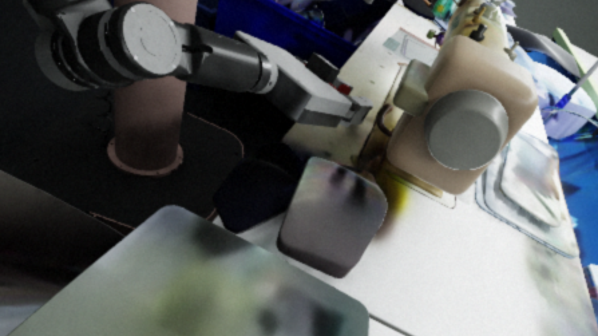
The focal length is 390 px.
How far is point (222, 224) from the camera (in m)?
0.438
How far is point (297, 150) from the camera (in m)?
0.581
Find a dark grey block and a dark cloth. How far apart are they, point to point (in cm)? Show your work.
Dark grey block: at (321, 241), depth ≈ 42.8 cm
Dark cloth: at (274, 188), depth ≈ 47.3 cm
Difference across the image ≈ 8.4 cm
Depth difference = 47.3 - 42.8 = 4.5 cm
Total distance = √(difference across the image² + depth difference²) = √(8.4² + 4.5²) = 9.5 cm
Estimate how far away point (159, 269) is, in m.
0.360
